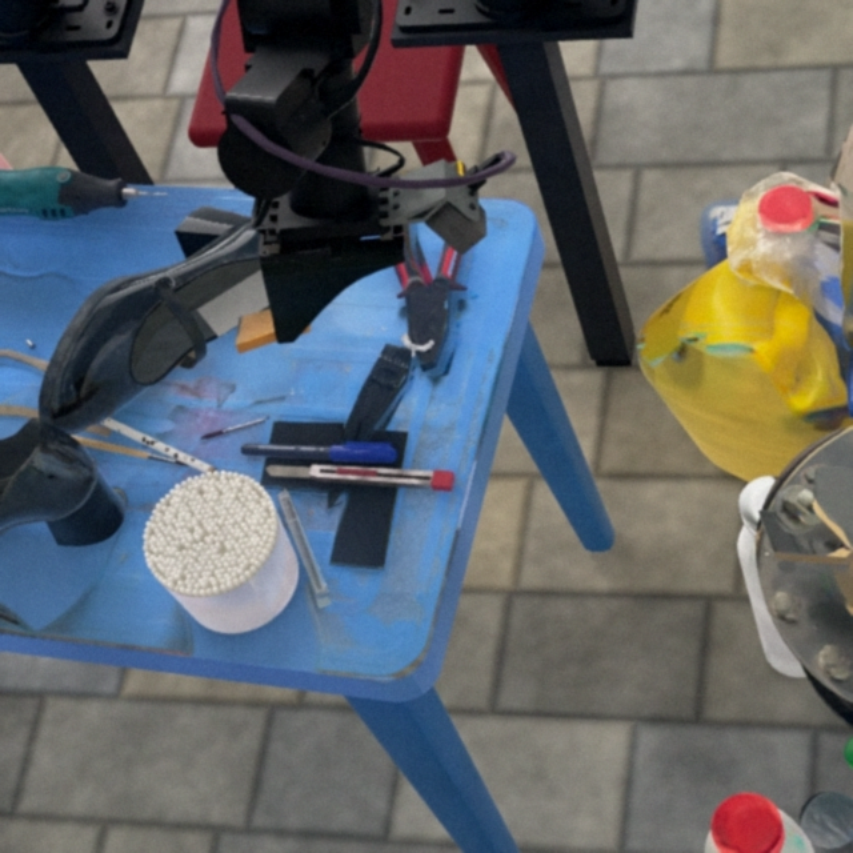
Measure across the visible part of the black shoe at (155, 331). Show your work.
Physical size ≈ 9.2 cm
Opposite edges: (113, 278), (186, 369)
Size in pixels = √((186 - 113)² + (369 - 278)²) = 117 px
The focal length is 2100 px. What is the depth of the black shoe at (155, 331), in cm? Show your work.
Depth = focal length · physical size / size in pixels = 2100 · 9.2 / 117 = 165.1 cm
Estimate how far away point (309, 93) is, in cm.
137.0
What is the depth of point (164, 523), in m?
1.53
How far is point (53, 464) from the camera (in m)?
1.54
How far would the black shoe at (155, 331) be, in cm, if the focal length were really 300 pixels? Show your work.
Depth = focal length · physical size / size in pixels = 300 · 9.2 / 117 = 23.6 cm
